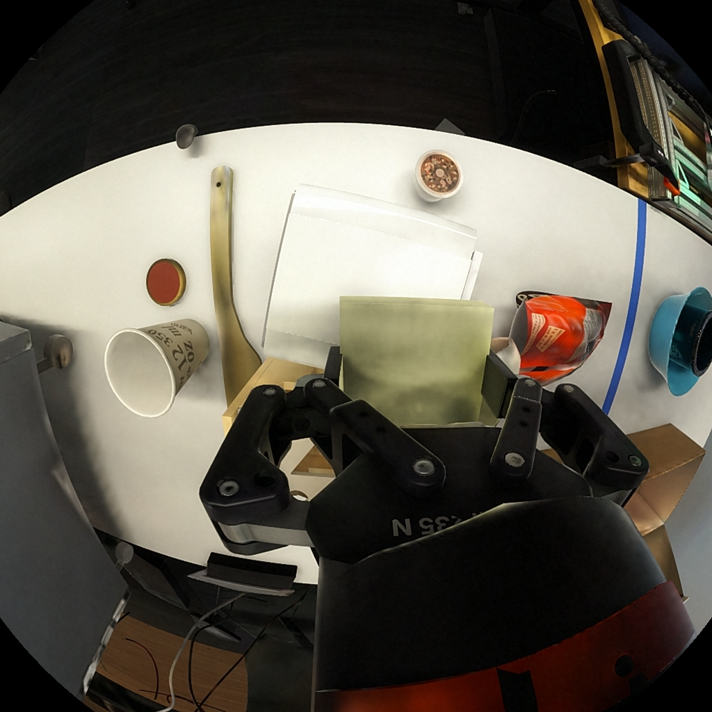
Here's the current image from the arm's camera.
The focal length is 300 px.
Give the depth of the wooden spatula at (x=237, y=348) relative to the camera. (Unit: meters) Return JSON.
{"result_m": 0.329}
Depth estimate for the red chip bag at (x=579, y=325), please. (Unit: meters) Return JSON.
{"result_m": 0.239}
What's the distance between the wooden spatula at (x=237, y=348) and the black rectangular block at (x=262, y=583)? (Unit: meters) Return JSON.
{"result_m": 0.480}
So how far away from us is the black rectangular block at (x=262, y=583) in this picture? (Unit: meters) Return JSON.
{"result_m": 0.464}
